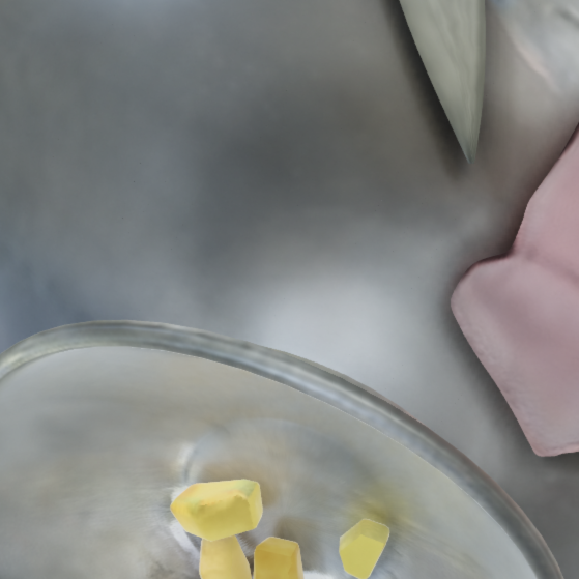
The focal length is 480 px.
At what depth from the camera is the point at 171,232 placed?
0.485 ft

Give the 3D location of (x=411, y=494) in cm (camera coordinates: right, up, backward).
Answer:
(3.8, -6.4, -13.5)

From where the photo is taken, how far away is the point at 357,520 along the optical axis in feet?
0.479

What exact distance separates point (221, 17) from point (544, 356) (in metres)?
0.133

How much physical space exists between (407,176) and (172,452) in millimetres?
120

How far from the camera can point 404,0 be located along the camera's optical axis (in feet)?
0.350

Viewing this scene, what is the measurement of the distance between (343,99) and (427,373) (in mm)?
82

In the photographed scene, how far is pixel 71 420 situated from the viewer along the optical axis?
0.134 metres

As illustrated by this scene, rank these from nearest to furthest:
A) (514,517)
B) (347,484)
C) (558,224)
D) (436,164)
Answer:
(514,517)
(558,224)
(436,164)
(347,484)

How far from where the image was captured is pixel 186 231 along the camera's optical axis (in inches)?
5.75

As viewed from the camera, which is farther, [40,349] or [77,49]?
[77,49]

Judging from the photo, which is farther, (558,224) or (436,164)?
(436,164)

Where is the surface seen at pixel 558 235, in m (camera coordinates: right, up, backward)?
(0.064, 0.014, -0.102)

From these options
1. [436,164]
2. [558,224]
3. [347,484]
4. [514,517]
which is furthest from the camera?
[347,484]

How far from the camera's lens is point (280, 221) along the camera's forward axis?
0.137 m

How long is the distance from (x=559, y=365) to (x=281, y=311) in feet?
0.261

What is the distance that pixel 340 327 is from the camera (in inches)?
5.42

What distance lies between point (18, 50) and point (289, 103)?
0.120m

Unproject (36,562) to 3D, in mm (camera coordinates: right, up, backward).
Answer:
(-91, -94, -133)

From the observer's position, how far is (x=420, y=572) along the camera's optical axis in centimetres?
13.7

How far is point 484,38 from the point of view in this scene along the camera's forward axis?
10.3cm

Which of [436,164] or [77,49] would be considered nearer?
[436,164]

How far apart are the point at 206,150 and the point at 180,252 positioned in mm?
33
